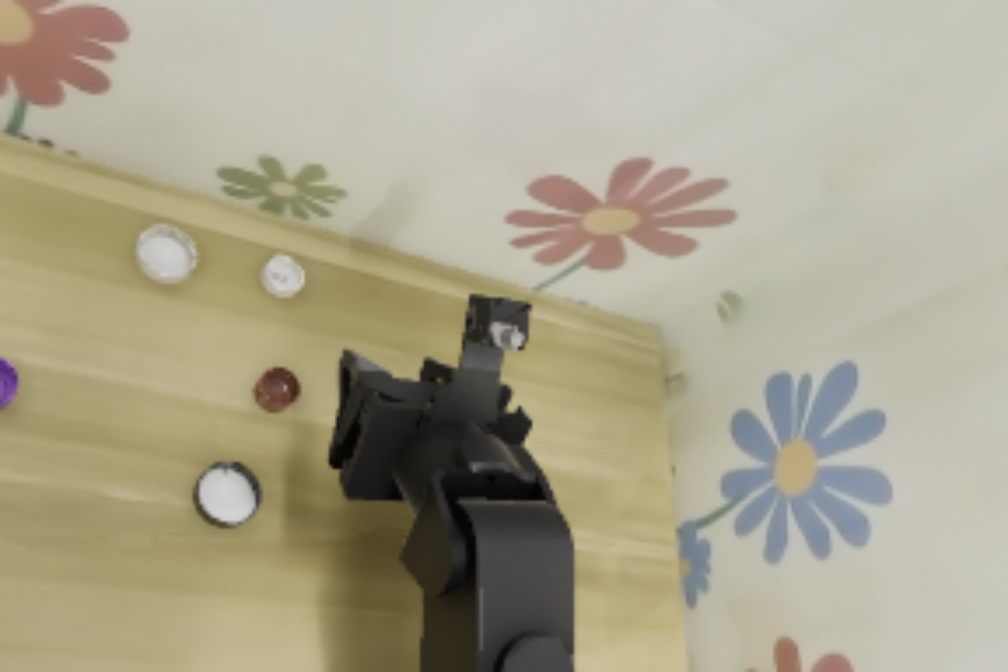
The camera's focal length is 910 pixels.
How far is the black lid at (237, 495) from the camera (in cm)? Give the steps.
Real span ≈ 4.6 cm
Opposite edges: (193, 495), (262, 495)
Apparent span = 262 - 193 = 69 px
Depth = focal length × real span / apparent span = 910 × 4.6 / 69 = 60.7 cm
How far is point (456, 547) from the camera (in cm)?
43.4
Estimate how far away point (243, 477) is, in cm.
61.8
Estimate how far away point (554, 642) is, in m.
0.43
